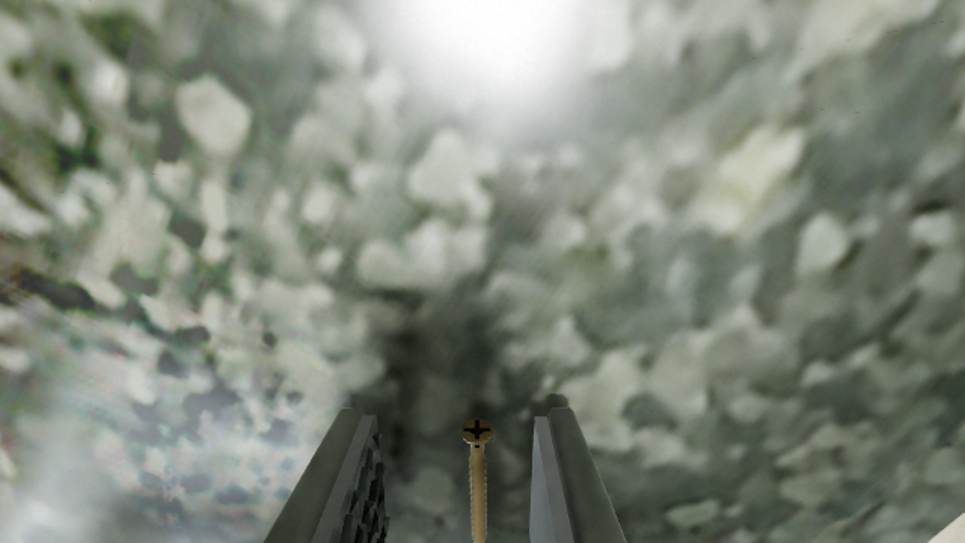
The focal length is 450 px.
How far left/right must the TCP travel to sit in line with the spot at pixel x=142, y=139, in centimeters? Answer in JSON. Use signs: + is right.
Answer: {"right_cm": -4.5}
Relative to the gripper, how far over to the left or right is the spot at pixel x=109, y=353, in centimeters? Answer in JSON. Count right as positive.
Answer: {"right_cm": -6.0}
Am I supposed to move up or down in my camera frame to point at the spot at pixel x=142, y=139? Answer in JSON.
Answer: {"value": "up"}
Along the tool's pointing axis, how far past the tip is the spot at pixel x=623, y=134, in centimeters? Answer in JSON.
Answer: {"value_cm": 0.7}
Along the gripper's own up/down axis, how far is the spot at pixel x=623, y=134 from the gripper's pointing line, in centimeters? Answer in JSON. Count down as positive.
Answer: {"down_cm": -5.5}
